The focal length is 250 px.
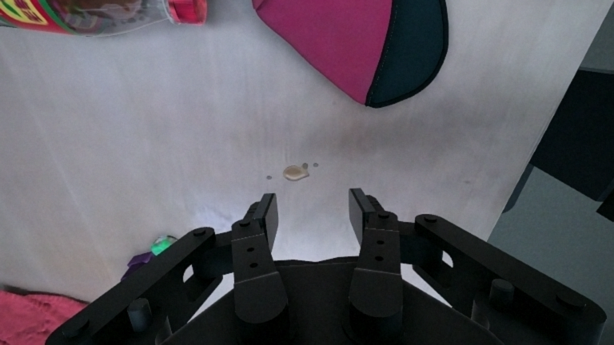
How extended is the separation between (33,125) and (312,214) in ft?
1.009

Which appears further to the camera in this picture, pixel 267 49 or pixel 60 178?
pixel 60 178

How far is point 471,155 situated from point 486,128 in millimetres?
32

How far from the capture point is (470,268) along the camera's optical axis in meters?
0.082

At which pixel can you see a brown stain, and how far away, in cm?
(296, 174), 28.5 cm

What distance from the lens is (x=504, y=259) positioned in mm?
79

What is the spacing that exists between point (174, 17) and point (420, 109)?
0.736 ft

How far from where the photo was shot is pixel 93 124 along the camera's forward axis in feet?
0.836

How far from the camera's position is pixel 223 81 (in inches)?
9.32

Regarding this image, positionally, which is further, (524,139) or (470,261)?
(524,139)

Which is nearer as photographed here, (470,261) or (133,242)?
(470,261)

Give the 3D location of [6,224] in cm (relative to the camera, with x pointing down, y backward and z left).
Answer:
(6.5, -31.5, 37.6)

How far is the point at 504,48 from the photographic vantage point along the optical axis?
0.226m

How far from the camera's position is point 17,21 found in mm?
168

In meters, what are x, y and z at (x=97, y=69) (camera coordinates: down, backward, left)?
(-0.095, -0.230, 0.192)

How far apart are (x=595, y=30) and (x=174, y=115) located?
391mm

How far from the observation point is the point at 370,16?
193 millimetres

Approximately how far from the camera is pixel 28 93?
24.0cm
